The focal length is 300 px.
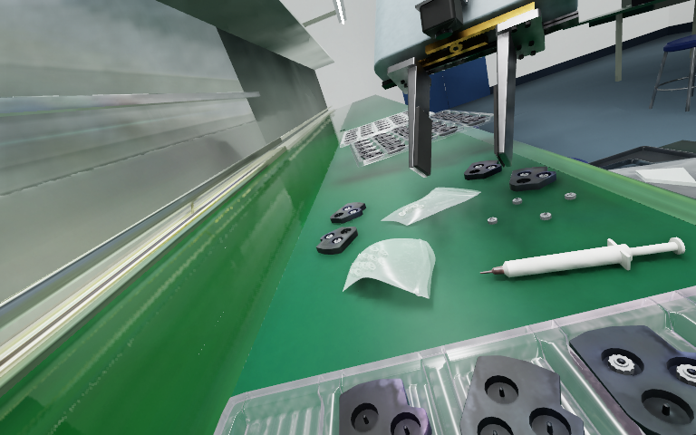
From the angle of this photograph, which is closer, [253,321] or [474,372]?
[474,372]

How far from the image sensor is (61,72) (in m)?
0.527

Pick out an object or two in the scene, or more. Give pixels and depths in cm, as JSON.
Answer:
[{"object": "white syringe", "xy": [613, 256], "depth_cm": 17.9}, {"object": "clear bag", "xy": [432, 202], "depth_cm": 32.9}]

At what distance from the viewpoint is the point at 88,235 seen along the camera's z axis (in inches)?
19.38

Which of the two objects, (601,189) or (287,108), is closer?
(601,189)

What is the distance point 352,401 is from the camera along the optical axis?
0.148 meters

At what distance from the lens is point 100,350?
0.983 ft

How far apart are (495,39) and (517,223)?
151 mm

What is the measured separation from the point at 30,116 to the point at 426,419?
0.663 metres

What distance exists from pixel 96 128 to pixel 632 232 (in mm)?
781

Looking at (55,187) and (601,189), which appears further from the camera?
(55,187)

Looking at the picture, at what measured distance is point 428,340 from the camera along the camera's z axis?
179mm

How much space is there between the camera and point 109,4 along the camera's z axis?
68.6 cm

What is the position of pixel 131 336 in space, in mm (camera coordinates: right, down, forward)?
(-220, 121, 304)

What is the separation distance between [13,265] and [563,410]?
1.923 feet

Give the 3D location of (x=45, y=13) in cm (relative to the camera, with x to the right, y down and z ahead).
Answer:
(-53.8, -36.4, 53.1)

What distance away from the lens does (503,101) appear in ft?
0.672

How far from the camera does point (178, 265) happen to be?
454 mm
